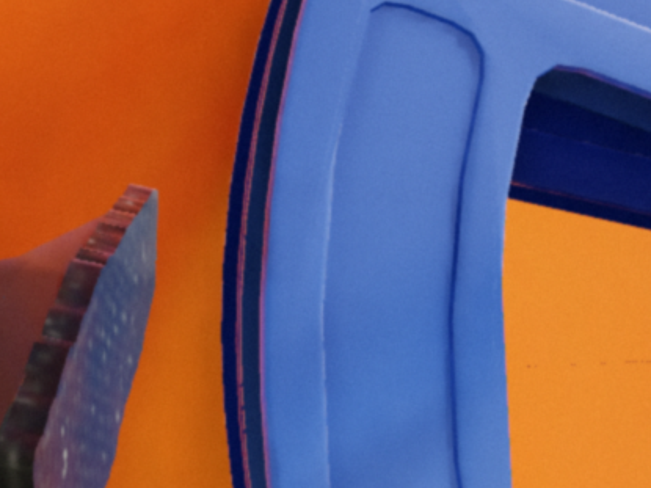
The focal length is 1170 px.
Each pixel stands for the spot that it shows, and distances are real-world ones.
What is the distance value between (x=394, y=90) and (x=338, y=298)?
1.04 inches

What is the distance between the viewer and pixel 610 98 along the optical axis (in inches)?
6.55

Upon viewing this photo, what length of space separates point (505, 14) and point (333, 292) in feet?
0.13

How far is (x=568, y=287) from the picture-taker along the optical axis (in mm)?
186

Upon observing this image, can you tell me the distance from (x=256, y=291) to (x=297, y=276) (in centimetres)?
1.6

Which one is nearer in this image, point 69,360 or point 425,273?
point 69,360

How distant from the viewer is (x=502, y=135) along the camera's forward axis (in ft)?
0.48

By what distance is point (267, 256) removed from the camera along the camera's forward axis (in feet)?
0.46

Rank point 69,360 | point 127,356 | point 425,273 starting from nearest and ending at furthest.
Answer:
point 69,360, point 127,356, point 425,273

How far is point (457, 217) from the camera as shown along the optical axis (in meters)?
0.14

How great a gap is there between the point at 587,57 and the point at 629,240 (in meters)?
0.05

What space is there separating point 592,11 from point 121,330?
0.07 m

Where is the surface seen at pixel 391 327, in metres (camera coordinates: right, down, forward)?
(0.008, 0.010, 0.143)

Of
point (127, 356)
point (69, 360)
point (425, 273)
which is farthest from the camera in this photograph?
point (425, 273)

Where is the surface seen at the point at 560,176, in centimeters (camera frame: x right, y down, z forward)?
(3.3, -1.0, 16.7)

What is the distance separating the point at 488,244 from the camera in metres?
0.14

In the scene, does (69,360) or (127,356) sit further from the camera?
(127,356)

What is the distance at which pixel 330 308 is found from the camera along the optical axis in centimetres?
14.1

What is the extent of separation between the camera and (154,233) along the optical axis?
0.423ft

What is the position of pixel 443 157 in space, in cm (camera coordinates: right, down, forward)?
(1.5, -1.1, 14.5)

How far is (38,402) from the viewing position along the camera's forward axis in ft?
0.27
